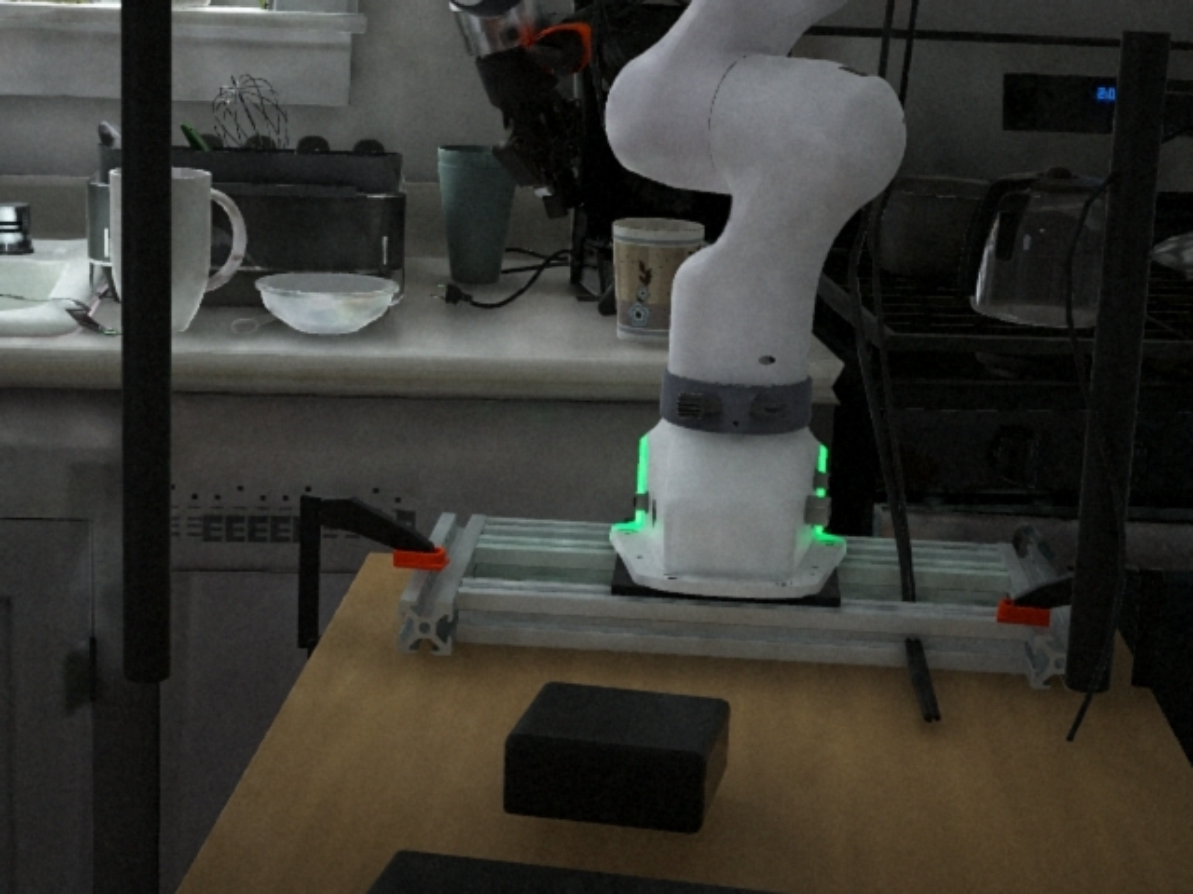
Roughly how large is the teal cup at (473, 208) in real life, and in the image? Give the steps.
Actual span: about 13.1 cm
Endpoints: (467, 284), (477, 167)
Apparent span = sqrt((477 - 467)^2 + (284 - 167)^2) = 117 px
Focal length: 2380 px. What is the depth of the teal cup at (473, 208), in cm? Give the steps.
Distance from the camera = focal length * actual span / apparent span = 2380 * 13.1 / 117 = 266.5 cm
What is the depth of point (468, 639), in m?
1.766
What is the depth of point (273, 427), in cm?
220.8
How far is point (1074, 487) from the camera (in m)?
2.228
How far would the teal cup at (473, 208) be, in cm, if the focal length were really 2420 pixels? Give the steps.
Distance from the camera = focal length * actual span / apparent span = 2420 * 13.1 / 117 = 271.0 cm
